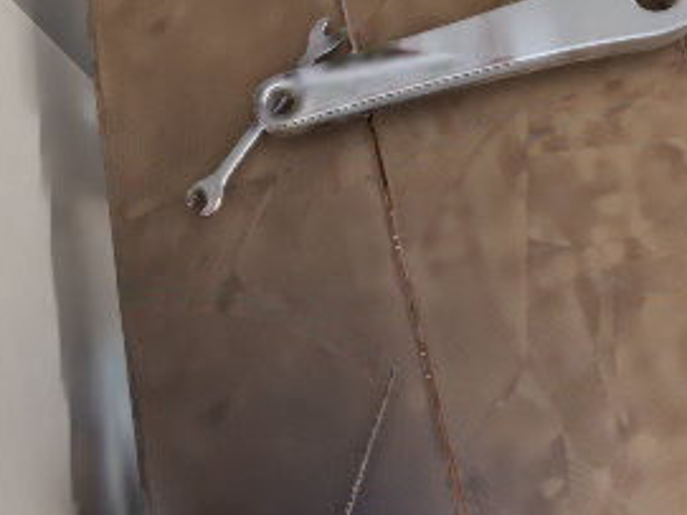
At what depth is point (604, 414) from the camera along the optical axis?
1.129 feet

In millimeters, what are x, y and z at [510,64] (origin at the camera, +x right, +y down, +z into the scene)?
(73, -85, 367)

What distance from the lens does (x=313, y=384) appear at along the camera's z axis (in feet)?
1.197

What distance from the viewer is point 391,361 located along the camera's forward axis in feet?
1.188

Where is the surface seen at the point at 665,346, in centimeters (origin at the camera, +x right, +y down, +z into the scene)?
(12.9, 3.5, 34.7)

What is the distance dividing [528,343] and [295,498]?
4.66 inches

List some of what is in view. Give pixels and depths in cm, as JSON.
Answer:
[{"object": "small spanner", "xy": [209, 186], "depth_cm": 39.1}]

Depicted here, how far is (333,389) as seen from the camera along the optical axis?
36.3cm

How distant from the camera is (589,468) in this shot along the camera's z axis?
34.0 centimetres

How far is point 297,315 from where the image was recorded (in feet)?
1.224

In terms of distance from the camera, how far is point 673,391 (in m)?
0.343

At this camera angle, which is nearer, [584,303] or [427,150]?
[584,303]

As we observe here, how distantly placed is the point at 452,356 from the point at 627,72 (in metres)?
0.149

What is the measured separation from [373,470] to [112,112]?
21.9cm

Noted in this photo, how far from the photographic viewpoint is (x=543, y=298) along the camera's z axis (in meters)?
0.359

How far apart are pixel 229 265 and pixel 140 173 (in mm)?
69
